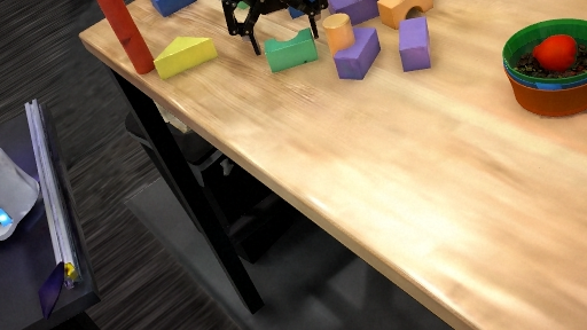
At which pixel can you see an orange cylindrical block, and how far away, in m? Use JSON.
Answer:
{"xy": [344, 39], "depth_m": 0.907}

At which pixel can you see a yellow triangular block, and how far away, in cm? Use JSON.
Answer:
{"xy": [174, 61], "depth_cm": 106.5}

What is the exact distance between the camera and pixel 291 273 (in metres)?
1.99

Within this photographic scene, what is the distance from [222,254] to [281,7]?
3.127ft

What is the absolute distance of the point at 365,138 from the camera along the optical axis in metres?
0.82

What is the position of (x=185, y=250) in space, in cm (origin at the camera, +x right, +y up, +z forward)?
(-37.2, -29.3, 219.9)

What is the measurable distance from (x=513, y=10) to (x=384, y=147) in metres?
0.32

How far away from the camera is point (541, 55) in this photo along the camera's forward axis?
29.49 inches

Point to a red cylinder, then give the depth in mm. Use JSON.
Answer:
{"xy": [116, 16], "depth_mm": 1036}

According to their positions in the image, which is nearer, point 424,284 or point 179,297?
point 424,284

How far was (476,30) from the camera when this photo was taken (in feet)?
3.03

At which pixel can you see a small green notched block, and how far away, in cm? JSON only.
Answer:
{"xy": [283, 61], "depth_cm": 98.4}

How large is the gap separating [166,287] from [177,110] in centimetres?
120.7

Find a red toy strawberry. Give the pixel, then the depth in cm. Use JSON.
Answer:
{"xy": [547, 50], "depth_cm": 74.3}

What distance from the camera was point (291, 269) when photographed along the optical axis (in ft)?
6.57

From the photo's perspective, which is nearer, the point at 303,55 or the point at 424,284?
the point at 424,284

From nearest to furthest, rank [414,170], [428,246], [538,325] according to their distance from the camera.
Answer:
[538,325]
[428,246]
[414,170]

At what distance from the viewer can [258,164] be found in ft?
2.77

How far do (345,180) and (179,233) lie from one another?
158.4 centimetres

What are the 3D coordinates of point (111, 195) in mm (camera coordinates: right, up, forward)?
(-721, -120, 2539)

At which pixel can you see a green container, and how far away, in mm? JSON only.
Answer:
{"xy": [514, 46], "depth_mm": 779}

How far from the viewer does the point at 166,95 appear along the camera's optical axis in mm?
1041

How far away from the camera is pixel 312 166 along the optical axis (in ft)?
2.65
